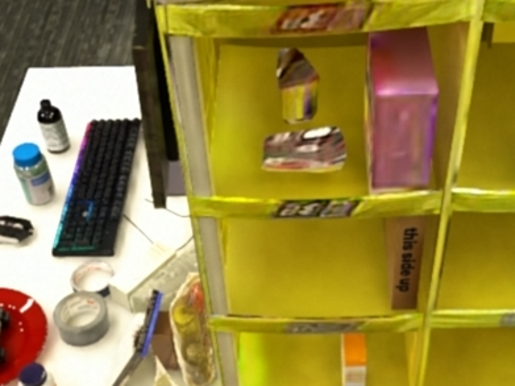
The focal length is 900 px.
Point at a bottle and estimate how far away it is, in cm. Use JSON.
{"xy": [33, 179], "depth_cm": 193.8}
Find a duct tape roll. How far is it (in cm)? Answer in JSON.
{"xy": [90, 302], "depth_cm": 177.0}
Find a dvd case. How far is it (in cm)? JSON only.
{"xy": [131, 356], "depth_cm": 155.1}
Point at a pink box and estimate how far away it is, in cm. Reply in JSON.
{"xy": [412, 112], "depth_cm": 97.1}
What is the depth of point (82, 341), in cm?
172.0
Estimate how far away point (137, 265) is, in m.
1.79
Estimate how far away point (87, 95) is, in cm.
227.0
